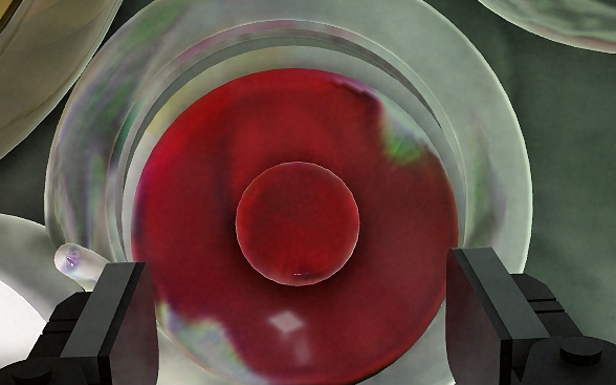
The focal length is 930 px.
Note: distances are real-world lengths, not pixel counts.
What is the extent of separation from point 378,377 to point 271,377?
3.2 centimetres

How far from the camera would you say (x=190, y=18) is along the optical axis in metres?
0.236

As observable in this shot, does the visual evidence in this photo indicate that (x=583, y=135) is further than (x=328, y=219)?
Yes

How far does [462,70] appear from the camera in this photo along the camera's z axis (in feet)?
0.788

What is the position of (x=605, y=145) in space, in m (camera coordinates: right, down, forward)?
(0.095, -0.015, 0.302)

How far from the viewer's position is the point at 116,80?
236 mm

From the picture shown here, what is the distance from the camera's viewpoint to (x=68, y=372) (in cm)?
11.4

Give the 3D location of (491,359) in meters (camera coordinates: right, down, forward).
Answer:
(0.025, 0.023, 0.127)

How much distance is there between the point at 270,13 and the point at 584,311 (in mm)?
145

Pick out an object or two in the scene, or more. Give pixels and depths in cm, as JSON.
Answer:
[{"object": "red pot lid", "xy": [331, 243], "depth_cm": 19.1}]

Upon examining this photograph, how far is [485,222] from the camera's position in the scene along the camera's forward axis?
233mm

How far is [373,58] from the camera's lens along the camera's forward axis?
0.221m

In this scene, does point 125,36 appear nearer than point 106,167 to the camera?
No

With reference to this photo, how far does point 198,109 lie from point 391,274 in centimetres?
5.9

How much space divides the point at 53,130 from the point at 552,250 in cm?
16.6

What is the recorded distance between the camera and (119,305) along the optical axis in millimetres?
136

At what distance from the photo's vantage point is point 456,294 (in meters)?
0.151
